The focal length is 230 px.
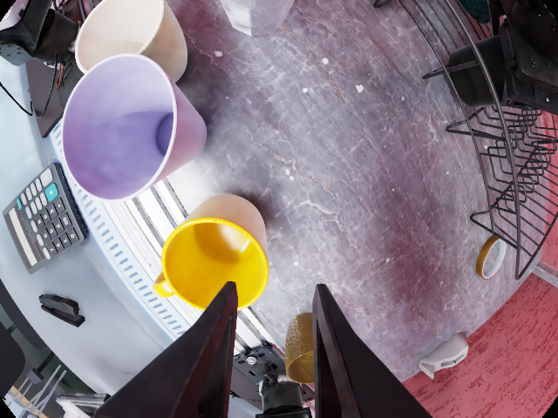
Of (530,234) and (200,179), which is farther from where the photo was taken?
(530,234)

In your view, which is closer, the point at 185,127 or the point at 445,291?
the point at 185,127

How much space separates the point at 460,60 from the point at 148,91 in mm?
322

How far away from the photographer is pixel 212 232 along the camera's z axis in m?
0.244

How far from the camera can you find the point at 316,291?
94 mm

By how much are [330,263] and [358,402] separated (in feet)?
0.795

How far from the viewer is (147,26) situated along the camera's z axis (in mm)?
152

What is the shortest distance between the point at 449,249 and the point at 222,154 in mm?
352

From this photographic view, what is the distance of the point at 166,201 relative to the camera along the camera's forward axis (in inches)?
9.43

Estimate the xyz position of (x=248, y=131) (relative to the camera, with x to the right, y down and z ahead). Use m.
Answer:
(-0.032, -0.080, 0.228)

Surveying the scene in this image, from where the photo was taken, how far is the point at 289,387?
28.4cm

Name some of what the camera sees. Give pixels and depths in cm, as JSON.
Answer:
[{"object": "purple cup", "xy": [119, 149], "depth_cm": 15.7}, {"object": "black dish rack", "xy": [514, 182], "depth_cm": 14.3}, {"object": "calculator", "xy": [30, 219], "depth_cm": 19.6}, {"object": "yellow cup", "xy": [197, 245], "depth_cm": 23.6}, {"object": "black stapler", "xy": [70, 313], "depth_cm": 24.7}, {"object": "desk accessory", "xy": [450, 347], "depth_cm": 34.0}]

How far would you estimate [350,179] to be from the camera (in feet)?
0.821

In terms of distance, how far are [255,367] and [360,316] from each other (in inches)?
7.00

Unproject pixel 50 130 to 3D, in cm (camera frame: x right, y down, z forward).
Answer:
(-30.9, -10.7, 18.9)

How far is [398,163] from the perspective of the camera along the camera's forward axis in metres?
0.250

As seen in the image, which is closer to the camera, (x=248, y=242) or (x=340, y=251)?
(x=248, y=242)

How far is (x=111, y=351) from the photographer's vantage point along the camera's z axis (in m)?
0.290
